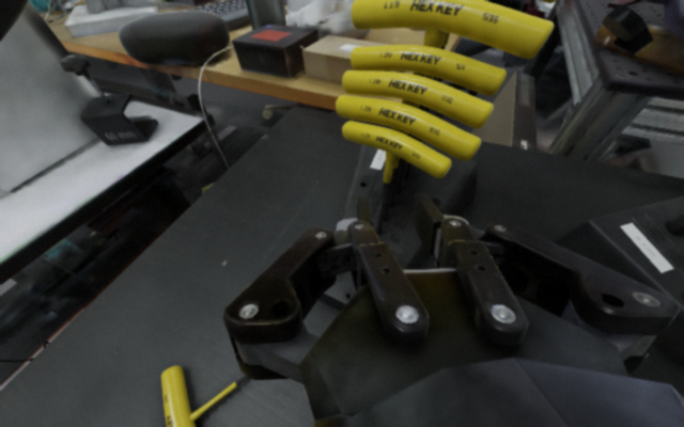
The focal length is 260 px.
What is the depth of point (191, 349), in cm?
21.2
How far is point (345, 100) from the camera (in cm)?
18.8
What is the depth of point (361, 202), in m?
0.15
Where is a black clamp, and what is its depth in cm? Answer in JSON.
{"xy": [113, 124], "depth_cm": 50.4}
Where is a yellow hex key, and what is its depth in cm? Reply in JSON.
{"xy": [426, 64], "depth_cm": 16.8}
